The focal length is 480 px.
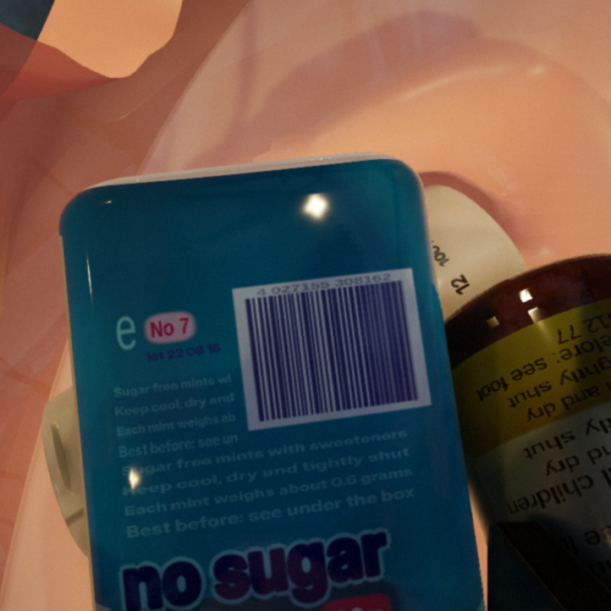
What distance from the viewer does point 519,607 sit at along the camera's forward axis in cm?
5.6

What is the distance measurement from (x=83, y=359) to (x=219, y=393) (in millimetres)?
20

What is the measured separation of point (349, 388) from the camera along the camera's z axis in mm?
67

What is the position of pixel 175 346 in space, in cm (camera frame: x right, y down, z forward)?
(-1.8, 0.6, 6.6)

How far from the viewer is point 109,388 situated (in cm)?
6.5

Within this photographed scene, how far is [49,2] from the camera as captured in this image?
43.9 cm

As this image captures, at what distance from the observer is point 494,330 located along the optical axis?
0.081 metres

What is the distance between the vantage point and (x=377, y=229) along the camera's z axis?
0.069 m

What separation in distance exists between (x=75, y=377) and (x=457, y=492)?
0.185 ft

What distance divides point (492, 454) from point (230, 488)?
4.2 cm

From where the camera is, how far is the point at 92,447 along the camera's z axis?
66mm

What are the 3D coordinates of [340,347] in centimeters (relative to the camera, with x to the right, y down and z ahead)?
(0.5, 0.6, 6.7)

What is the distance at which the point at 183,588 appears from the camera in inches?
2.51

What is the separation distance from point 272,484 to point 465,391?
0.125 ft

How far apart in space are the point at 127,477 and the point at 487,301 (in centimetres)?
6.2

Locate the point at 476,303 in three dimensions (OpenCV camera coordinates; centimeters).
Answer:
(3.0, 0.0, 8.4)

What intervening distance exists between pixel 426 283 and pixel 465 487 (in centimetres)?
3.0

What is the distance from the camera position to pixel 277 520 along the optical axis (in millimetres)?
65
